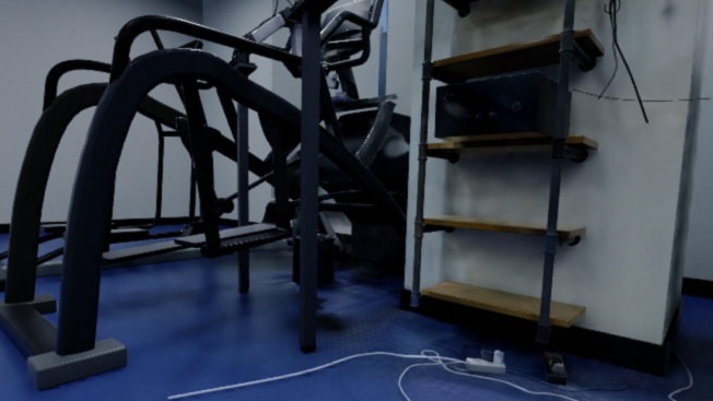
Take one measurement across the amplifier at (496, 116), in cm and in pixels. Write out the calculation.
Real span ≈ 17.7 cm
Opposite edges: (494, 77), (498, 139)
Span in pixels = √((498 - 494)² + (139 - 77)²) = 62 px
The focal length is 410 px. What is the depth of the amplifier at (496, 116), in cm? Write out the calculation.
Depth = focal length × real span / span in pixels = 410 × 17.7 / 62 = 117.0 cm
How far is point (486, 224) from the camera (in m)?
1.309
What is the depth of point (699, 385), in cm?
115.3
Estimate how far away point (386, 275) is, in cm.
247.6
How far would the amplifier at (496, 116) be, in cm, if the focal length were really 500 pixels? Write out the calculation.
Depth = focal length × real span / span in pixels = 500 × 17.7 / 62 = 142.7 cm
